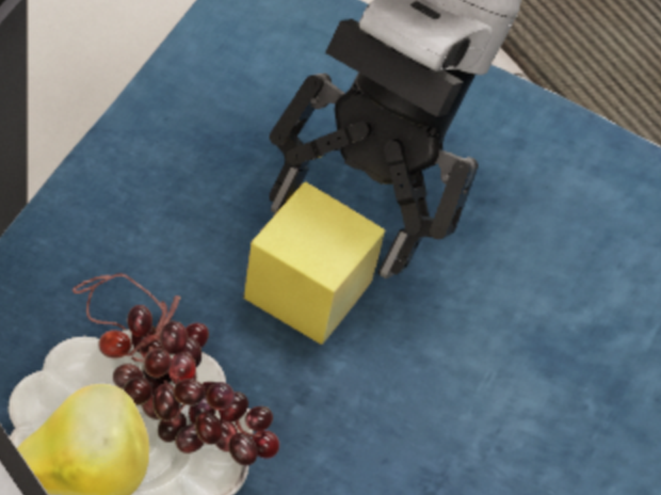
[request] Judging from the image, how far is the yellow cube located at [317, 245] from the spot at [483, 437]?
[reply] 0.18 metres.
[request] What depth does the camera see the spot at [552, 247] at?
[reply] 1.76 metres.
[request] What depth does the camera see the dark red grapes located at [185, 377] at?
[reply] 1.58 metres.
